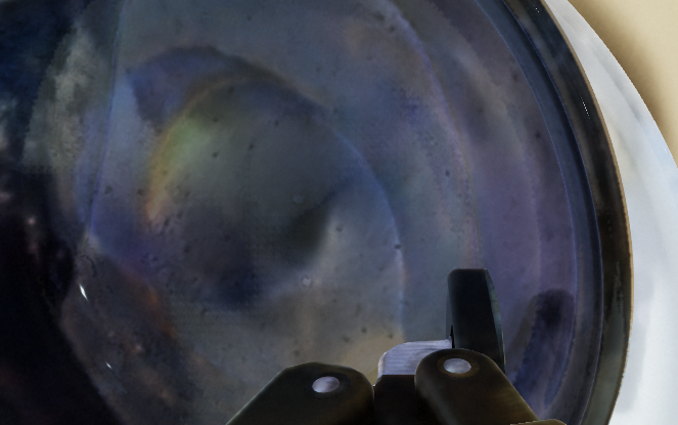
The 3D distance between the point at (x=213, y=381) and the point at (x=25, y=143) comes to 87 mm.
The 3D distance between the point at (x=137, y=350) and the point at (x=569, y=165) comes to 159 mm.
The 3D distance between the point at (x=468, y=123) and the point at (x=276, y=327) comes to 90 mm.
